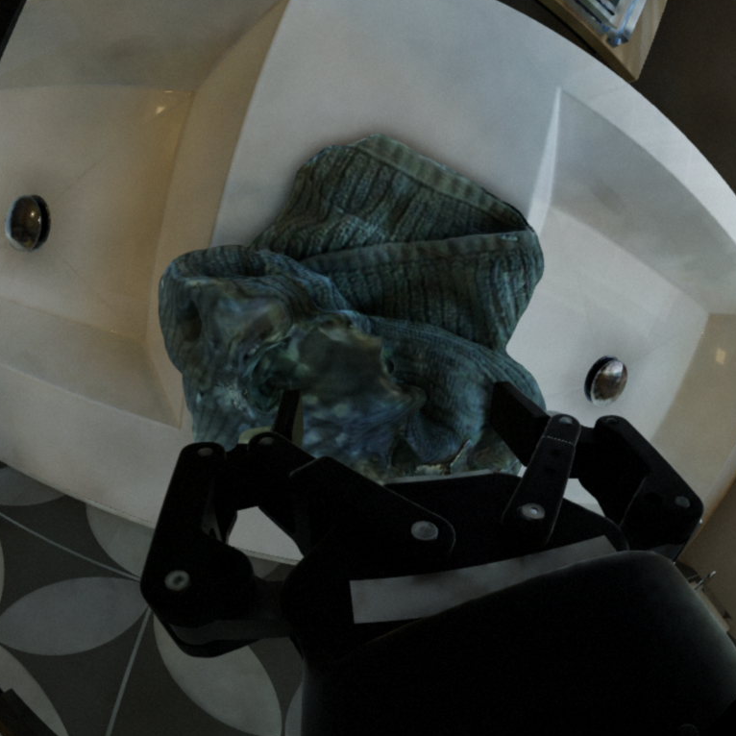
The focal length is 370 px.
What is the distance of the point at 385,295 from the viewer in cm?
22.2

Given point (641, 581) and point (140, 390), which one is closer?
point (641, 581)

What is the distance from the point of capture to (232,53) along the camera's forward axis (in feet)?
0.65

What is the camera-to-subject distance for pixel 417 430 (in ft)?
0.58

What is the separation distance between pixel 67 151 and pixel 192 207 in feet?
0.71

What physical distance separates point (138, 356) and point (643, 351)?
0.63m

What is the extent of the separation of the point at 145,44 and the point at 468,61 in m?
0.26

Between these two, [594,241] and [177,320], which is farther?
[594,241]

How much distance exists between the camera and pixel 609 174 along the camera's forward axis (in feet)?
0.84

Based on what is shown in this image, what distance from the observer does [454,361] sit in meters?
0.19

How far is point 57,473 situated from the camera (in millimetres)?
256

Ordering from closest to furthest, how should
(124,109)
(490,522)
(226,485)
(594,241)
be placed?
(490,522), (226,485), (124,109), (594,241)

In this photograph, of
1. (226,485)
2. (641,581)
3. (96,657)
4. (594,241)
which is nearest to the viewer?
(641,581)

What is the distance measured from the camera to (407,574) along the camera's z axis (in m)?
0.07

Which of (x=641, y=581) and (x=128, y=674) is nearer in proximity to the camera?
(x=641, y=581)

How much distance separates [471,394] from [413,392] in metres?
0.05

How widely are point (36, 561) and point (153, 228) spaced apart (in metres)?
0.33

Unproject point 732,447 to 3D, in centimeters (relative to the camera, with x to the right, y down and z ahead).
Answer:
(59.5, 13.8, 38.4)

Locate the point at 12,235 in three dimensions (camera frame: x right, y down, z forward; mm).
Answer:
(-395, -144, 255)

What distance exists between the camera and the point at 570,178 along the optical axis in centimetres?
28.2

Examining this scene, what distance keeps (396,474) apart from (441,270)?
0.12 m

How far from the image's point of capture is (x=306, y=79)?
0.567ft

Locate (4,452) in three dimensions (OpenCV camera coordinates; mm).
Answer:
(-371, 97, 242)
